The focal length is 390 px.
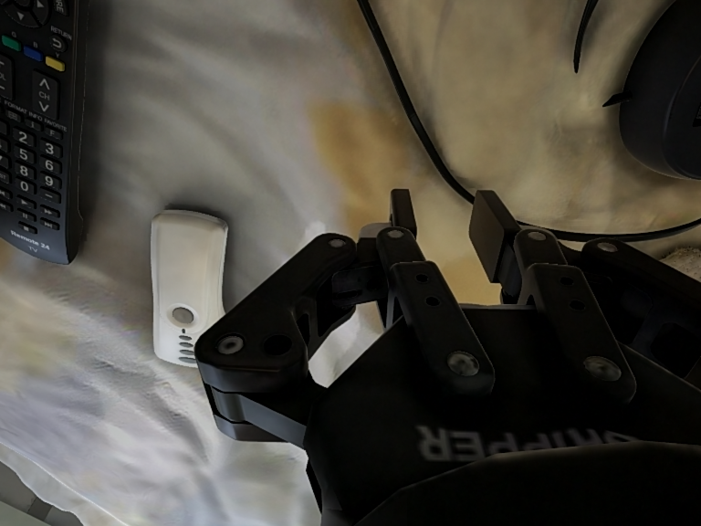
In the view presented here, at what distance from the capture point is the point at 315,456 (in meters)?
0.068

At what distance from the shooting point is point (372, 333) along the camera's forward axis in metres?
0.308

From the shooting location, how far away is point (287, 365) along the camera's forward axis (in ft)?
0.258

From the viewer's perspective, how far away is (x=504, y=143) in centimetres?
22.4

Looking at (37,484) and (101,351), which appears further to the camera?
(37,484)

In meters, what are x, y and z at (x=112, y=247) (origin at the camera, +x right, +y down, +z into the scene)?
(-0.170, -0.011, 0.277)

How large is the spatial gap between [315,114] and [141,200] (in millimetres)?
138

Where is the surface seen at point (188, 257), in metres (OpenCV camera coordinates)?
(-0.106, -0.004, 0.255)

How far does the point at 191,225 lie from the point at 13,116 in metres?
0.104

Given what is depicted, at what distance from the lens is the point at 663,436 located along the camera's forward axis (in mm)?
67

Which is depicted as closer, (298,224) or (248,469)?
(298,224)

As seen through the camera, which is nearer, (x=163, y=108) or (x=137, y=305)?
(x=163, y=108)

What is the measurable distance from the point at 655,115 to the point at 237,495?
511 mm

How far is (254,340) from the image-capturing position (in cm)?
8.3

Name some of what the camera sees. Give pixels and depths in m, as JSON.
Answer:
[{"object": "white remote control", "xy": [191, 279], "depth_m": 0.260}]

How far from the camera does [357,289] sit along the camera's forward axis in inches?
4.78

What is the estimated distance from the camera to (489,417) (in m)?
0.070

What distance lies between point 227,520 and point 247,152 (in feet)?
1.593
